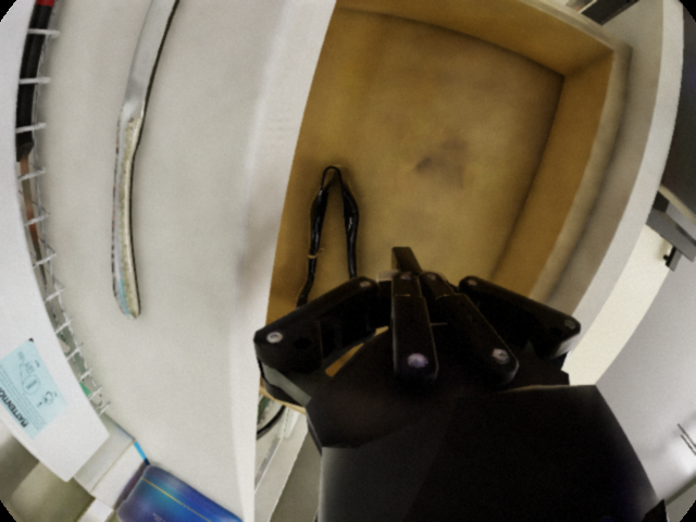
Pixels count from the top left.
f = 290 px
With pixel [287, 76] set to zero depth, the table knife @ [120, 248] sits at 0.029 m.
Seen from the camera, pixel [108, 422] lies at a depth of 0.274 m.
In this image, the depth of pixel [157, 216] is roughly 0.111 m.
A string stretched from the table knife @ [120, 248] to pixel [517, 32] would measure 0.285 m.
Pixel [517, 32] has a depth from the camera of 0.136 m.
